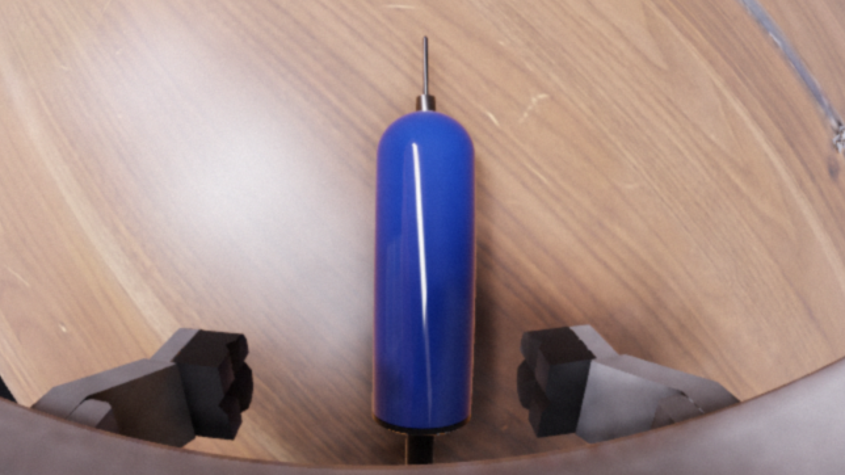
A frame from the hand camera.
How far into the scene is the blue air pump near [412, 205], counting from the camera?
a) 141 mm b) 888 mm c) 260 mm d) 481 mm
a
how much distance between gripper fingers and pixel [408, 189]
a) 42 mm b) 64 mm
b
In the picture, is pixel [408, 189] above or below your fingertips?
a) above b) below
a
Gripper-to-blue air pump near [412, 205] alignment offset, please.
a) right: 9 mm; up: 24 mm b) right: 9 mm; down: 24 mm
a
